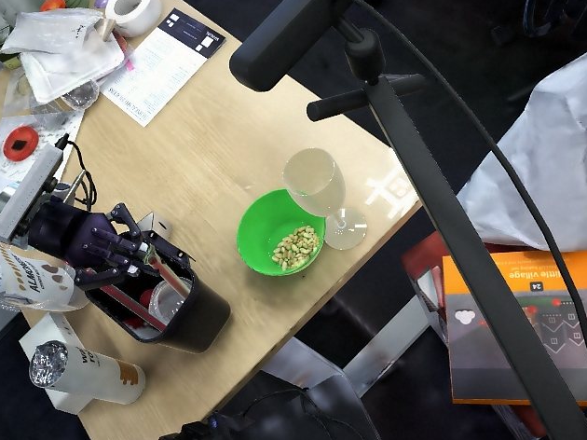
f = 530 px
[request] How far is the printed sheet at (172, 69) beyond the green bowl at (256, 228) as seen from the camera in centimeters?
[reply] Depth difference is 29.3 cm.
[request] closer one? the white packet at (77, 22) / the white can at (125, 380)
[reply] That would be the white can.
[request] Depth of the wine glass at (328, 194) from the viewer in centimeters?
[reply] It's 74.4 cm away.
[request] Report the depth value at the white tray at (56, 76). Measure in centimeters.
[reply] Roughly 124.6 cm from the viewpoint.
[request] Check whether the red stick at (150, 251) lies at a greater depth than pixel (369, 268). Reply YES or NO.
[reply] NO
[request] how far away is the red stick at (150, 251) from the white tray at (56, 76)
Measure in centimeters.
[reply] Straight line: 76.3 cm.
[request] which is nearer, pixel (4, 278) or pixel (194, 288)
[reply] It looks like pixel (194, 288) is nearer.
